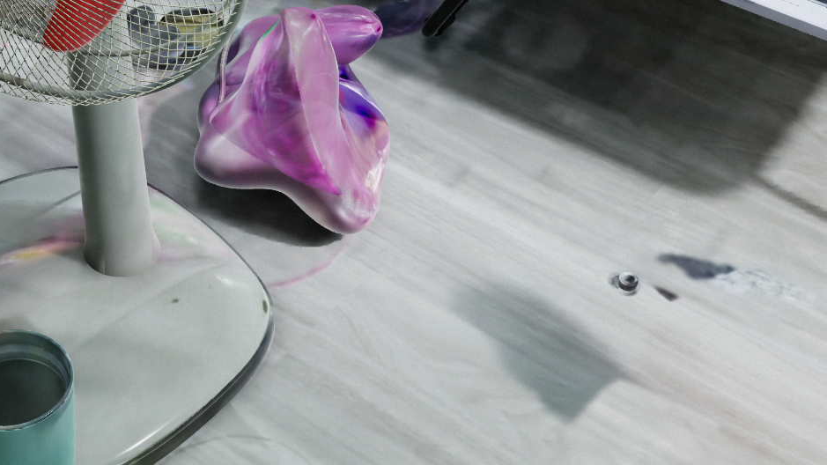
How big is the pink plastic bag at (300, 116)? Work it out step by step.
True size: about 18.1 cm
Opposite edges: (197, 109), (386, 122)
Apparent size = sqrt((386 - 197)^2 + (122 - 109)^2) = 189 px
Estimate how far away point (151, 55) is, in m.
1.822
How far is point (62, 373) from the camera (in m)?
1.275
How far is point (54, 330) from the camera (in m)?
1.475
